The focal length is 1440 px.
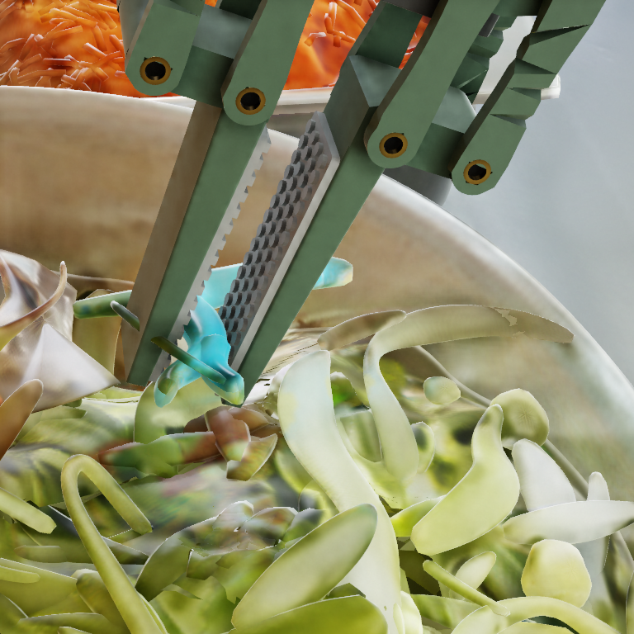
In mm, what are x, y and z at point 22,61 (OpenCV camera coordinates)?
(-113, -98, 553)

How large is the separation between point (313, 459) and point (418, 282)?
0.356 ft

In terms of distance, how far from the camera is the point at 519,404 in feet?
1.381

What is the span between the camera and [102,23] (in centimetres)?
55.3

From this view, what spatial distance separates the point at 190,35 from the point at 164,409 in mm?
146

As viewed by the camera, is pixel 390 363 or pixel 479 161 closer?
pixel 479 161

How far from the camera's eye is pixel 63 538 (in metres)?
0.356

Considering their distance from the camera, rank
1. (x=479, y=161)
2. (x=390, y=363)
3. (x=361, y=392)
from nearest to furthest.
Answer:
(x=479, y=161)
(x=361, y=392)
(x=390, y=363)

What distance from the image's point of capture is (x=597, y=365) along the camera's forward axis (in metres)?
0.433

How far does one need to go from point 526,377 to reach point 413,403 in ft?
0.118

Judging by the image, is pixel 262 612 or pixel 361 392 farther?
pixel 361 392

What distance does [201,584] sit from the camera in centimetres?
32.4

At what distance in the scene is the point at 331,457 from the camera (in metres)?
0.383

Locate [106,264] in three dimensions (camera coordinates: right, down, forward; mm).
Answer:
(-74, -18, 509)

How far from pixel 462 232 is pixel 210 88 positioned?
0.640 feet

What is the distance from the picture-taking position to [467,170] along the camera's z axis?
0.995ft

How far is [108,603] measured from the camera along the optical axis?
0.317 metres
